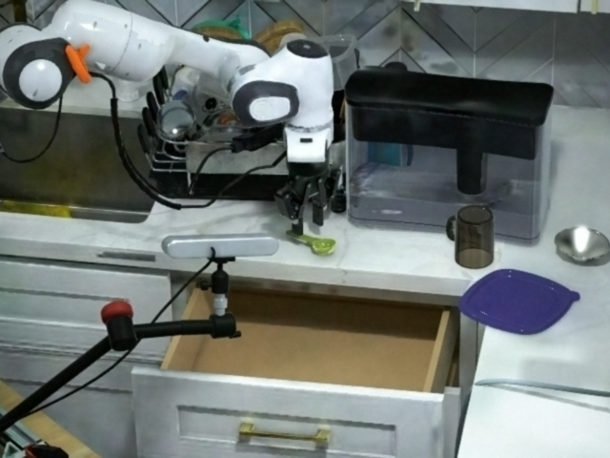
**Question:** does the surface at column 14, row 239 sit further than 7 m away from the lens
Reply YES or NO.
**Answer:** NO

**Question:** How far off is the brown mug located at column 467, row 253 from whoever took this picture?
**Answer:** 3.71 m

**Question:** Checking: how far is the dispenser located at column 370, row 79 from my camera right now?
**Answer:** 3.77 m

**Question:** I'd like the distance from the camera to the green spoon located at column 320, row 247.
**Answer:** 3.75 m

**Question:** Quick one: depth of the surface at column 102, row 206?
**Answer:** 4.36 m

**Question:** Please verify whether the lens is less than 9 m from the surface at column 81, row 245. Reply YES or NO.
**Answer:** YES

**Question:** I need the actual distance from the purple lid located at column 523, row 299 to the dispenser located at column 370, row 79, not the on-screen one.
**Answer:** 0.47 m

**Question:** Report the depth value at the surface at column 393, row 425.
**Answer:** 3.56 m

